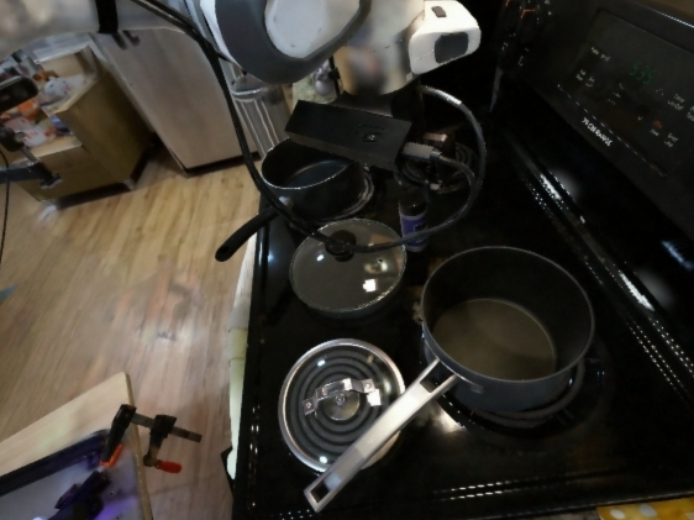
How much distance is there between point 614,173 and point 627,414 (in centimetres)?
33.2

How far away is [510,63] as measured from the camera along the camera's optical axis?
0.643 meters

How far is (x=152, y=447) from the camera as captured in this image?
0.693 m

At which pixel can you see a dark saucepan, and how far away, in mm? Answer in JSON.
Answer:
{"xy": [500, 355], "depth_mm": 449}

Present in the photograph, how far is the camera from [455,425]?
41.9 centimetres

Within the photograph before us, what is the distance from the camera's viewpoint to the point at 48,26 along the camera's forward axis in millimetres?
242

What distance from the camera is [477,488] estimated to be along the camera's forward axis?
0.374 metres

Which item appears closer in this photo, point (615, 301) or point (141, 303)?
point (615, 301)

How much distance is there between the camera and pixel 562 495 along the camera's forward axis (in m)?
0.352

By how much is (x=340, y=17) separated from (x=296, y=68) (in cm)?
4.3

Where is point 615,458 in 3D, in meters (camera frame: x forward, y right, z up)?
(0.368, 0.293, -0.218)

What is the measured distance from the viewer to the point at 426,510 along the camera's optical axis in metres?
0.366

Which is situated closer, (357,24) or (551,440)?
(357,24)

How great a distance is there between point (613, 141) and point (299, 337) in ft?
1.661

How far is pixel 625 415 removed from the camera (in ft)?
1.286

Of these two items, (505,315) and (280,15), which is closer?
(280,15)

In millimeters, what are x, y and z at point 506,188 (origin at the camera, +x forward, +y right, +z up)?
(665, 307, 137)

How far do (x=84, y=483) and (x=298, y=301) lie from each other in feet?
1.625
